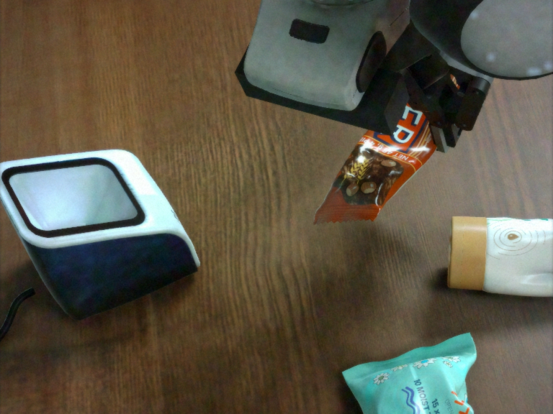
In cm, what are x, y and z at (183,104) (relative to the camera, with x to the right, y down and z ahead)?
(-7.1, -7.8, 112.4)

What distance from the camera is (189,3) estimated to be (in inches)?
47.55

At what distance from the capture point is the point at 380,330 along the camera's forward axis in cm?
95.4

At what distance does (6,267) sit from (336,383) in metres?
0.253

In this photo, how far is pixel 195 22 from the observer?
1.190 m

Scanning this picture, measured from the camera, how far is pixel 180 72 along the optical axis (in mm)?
1150

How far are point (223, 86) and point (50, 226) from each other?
213mm

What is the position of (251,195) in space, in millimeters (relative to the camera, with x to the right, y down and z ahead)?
(-18, -8, 1050)

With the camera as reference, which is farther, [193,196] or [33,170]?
[193,196]

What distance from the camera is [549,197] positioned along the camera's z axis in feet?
3.347

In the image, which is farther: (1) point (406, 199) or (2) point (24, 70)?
(2) point (24, 70)

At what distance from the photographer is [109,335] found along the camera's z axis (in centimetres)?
97.4

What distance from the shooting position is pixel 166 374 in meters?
0.946

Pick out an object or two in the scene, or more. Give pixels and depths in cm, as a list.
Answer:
- white tube bottle (487,246): 93.6 cm
- blue white barcode scanner (69,211): 98.9 cm

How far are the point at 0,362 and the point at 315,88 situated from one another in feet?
1.063

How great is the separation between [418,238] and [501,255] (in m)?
0.084

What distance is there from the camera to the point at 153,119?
3.658ft

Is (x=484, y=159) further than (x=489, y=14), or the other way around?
(x=484, y=159)
